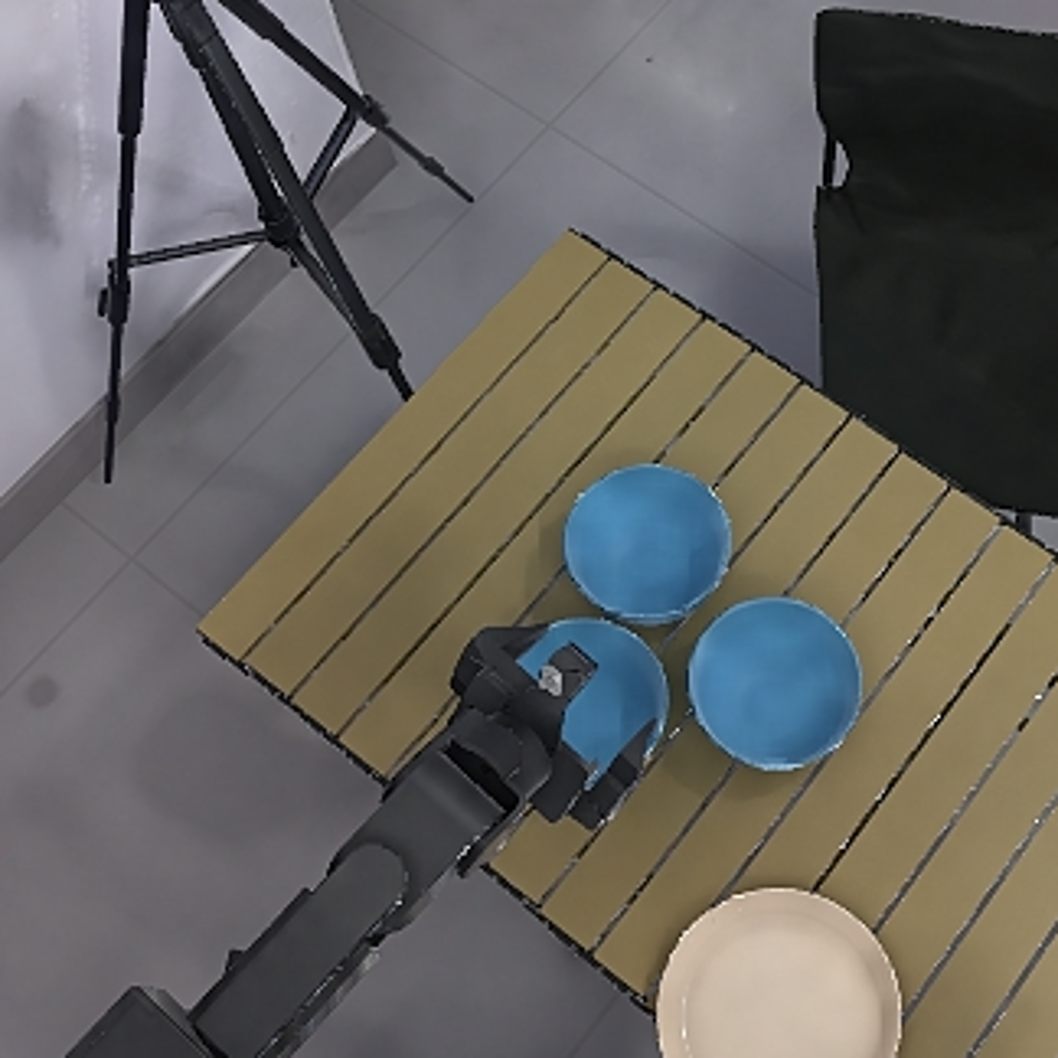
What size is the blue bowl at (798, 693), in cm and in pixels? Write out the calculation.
Actual size ~ 14.0 cm
Edge pixels: (685, 684), (861, 684)
Size in the image = 861 - 685 = 176 px
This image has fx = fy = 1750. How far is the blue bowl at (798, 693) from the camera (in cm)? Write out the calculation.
Distance = focal length * actual size / size in the image = 1750 * 14.0 / 176 = 139.2 cm
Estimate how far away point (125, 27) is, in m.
1.402
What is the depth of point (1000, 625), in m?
1.466
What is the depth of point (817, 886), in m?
1.399
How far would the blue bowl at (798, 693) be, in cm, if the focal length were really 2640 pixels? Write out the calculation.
Distance = focal length * actual size / size in the image = 2640 * 14.0 / 176 = 210.0 cm
